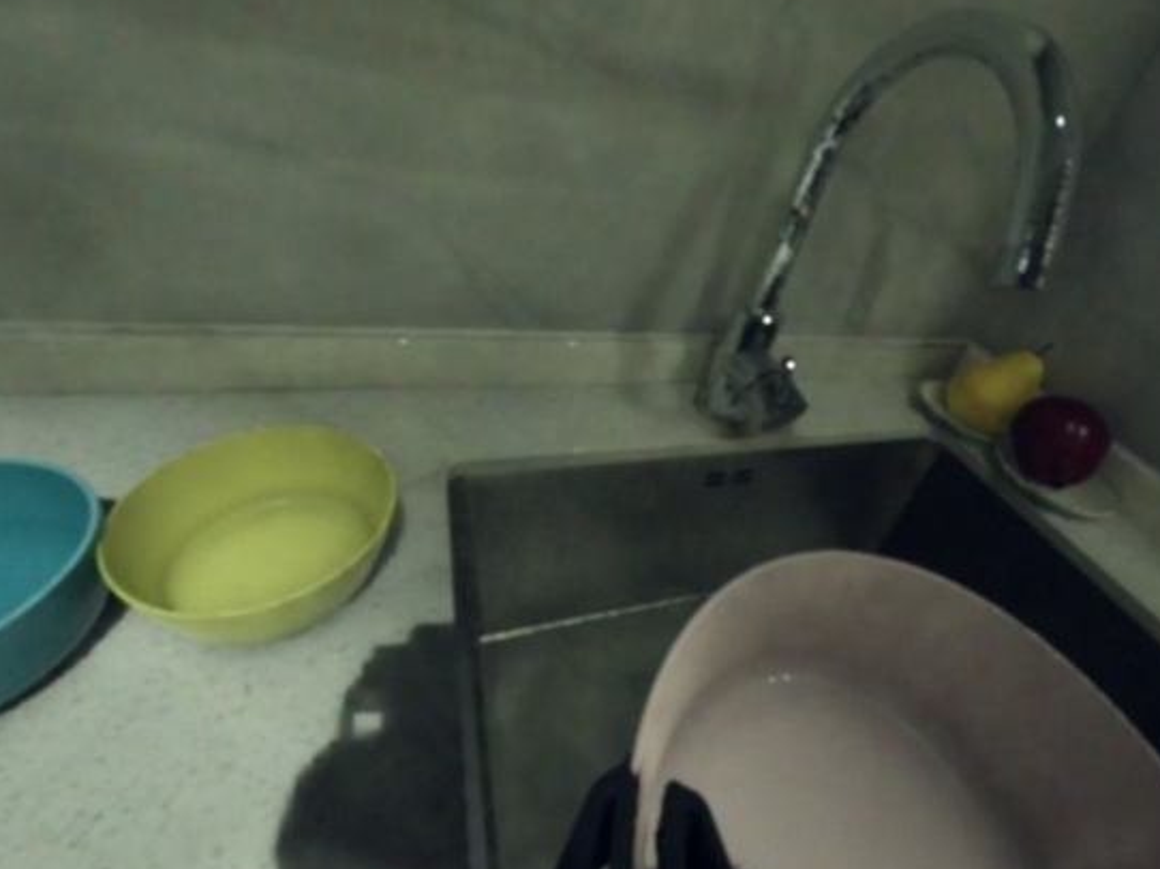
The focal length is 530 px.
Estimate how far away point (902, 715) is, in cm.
15.0
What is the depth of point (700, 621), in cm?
11.6
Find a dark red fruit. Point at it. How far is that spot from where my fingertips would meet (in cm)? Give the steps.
Where the fingertips would meet: at (632, 802), depth ~ 9.3 cm
Dark red fruit: at (1058, 433), depth ~ 47.8 cm
Ahead = object depth - fingertip depth = 47.8 - 9.3 = 38.5 cm
Right of the fingertips ~ 37.7 cm
Down from the fingertips ~ -2.4 cm
Total distance = sqrt(ahead**2 + right**2 + down**2) = sqrt(38.5**2 + 37.7**2 + (-2.4)**2) = 53.9 cm
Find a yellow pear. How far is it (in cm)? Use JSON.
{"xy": [1004, 392], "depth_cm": 53.7}
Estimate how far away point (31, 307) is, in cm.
32.5
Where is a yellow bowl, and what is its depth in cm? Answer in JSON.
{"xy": [283, 508], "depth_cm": 31.2}
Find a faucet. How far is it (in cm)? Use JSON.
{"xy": [784, 399], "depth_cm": 40.0}
